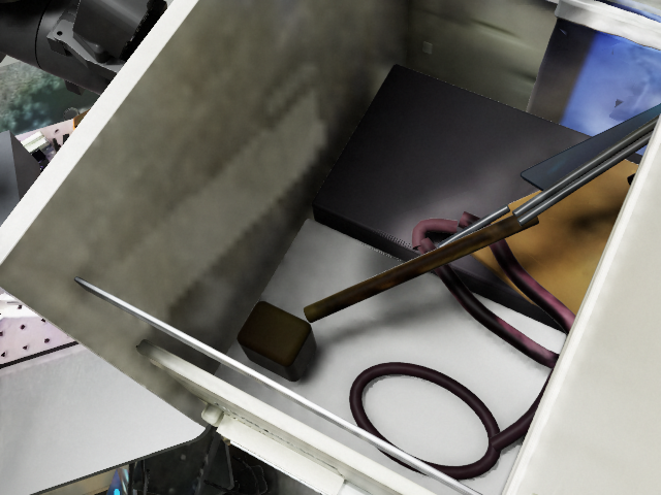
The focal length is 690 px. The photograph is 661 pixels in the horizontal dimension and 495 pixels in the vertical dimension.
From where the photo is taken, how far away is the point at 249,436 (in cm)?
43.6

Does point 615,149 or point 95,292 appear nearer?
point 95,292

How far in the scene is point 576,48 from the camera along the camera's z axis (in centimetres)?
42.6

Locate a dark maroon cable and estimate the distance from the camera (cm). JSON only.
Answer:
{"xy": [453, 386], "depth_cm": 41.7}

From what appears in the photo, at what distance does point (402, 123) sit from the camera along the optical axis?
1.618 ft

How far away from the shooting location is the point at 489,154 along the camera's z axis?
0.478 meters

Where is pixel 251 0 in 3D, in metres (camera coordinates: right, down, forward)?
(-0.035, -0.110, 0.308)

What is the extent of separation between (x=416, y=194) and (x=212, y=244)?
15.7cm

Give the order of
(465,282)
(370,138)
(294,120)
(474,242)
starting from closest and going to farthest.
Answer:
1. (474,242)
2. (294,120)
3. (465,282)
4. (370,138)

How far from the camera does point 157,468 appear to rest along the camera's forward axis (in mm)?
1312

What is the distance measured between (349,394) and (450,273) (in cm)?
9.6

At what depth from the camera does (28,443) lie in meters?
0.746

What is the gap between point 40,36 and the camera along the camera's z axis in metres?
0.414

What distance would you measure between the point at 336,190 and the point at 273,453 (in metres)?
0.178

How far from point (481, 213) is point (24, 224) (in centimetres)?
30.4

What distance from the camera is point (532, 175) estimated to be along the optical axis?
393 millimetres

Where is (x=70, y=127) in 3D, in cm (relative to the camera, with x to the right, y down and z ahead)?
(-33.5, -15.5, 89.2)

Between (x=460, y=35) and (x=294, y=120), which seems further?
(x=460, y=35)
